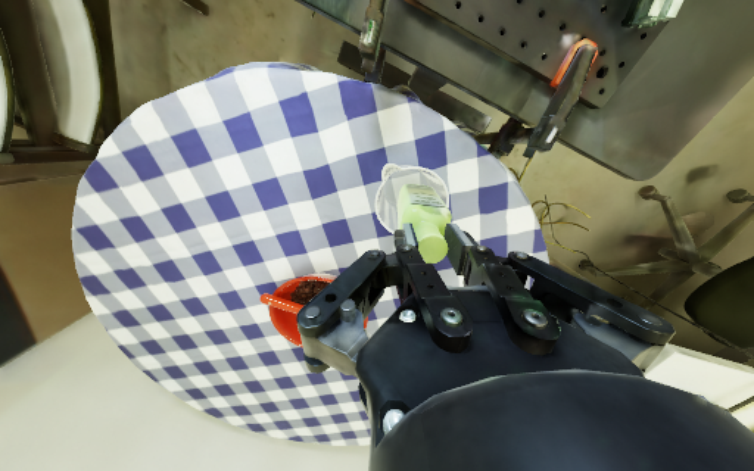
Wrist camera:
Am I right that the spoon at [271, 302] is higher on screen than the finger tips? No.
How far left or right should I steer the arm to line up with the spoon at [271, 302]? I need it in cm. It's 20.3 centimeters left.
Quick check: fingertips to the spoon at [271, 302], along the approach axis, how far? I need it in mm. 107 millimeters forward.
